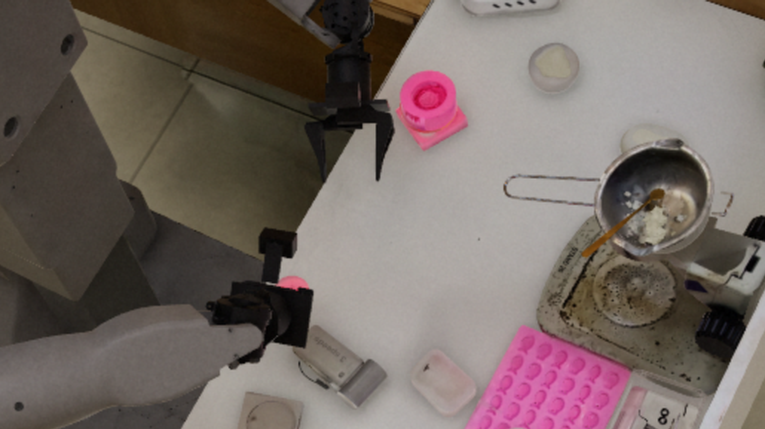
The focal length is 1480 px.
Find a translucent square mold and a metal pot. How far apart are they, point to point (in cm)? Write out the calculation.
Translucent square mold: at (431, 373), depth ~ 189.2 cm
Metal pot: at (624, 184), depth ~ 171.1 cm
Gap across the image ~ 29.8 cm
Depth gap = 189.2 - 171.1 = 18.1 cm
Distance = sqrt(gap across the image**2 + depth gap**2) = sqrt(29.8**2 + 18.1**2) = 34.9 cm
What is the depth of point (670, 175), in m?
1.703
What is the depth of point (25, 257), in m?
2.009
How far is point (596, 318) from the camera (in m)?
1.882
